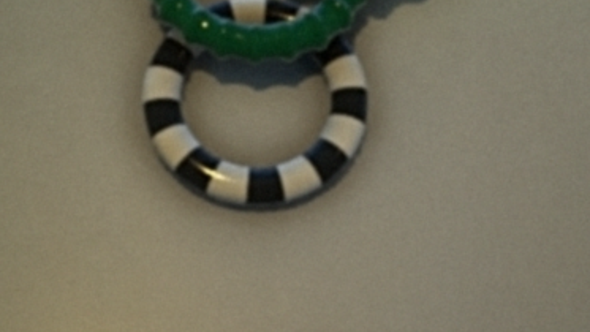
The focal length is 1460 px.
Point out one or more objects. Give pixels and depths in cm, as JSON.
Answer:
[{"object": "striped ring", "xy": [158, 95], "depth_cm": 39.1}]

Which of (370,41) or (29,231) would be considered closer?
(29,231)

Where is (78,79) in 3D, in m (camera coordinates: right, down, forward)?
(-0.059, -0.024, 0.400)

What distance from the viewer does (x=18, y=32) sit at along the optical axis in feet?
1.325

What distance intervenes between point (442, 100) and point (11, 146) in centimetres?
11.8

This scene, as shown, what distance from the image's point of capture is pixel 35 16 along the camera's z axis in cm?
40.6

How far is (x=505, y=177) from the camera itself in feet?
1.305

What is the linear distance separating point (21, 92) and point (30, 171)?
0.076 feet

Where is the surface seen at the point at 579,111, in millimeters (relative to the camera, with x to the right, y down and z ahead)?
(79, -15, 406)

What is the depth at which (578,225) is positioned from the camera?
0.394m

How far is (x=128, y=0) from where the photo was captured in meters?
0.410

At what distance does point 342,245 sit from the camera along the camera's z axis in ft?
1.273

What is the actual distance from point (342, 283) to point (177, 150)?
0.056 meters

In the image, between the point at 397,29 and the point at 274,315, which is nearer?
the point at 274,315

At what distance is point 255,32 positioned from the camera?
1.266 feet

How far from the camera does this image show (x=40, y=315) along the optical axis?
37.6 centimetres

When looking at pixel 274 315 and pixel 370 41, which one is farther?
pixel 370 41

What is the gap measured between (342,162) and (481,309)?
0.053 metres
